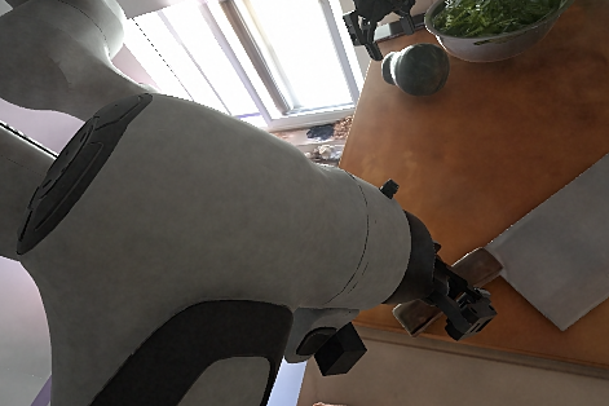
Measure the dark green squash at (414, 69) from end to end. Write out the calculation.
Real size ≈ 13.1 cm
Edges: (381, 69), (449, 69)
Size in the image = 449 − 381 = 68 px
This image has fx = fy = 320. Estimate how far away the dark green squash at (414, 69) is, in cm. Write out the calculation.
Distance = focal length × real size ÷ size in the image = 320 × 13.1 ÷ 68 = 61.6 cm
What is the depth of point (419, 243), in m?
0.225
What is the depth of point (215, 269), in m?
0.124
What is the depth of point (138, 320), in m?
0.119
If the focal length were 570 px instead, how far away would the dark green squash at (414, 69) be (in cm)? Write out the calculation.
Distance = focal length × real size ÷ size in the image = 570 × 13.1 ÷ 68 = 109.8 cm
